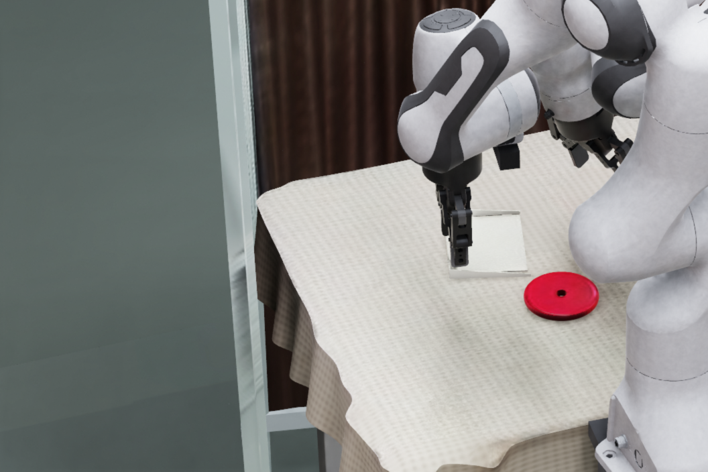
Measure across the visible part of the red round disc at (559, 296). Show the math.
Physical size ≈ 9.7 cm
Edge pixels: (523, 296), (599, 296)
Size in the image = 599 - 523 = 76 px
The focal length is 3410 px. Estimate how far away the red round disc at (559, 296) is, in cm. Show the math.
Depth = focal length · physical size / size in the image = 3410 · 9.7 / 76 = 435.2 cm
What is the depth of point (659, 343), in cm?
398.4
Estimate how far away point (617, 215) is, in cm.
386.3
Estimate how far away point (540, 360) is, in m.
4.300
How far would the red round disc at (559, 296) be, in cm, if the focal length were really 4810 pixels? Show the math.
Depth = focal length · physical size / size in the image = 4810 · 9.7 / 76 = 613.9 cm
